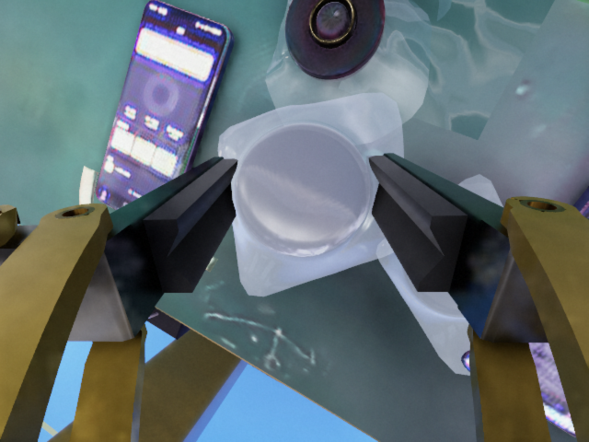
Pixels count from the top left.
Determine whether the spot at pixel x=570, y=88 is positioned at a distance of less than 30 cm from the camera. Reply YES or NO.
YES.
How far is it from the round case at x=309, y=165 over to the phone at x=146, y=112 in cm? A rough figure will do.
Looks like 16 cm.
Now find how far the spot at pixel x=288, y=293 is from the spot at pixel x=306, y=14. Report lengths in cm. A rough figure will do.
It comes to 18 cm.
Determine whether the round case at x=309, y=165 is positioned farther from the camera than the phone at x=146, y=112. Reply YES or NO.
NO.
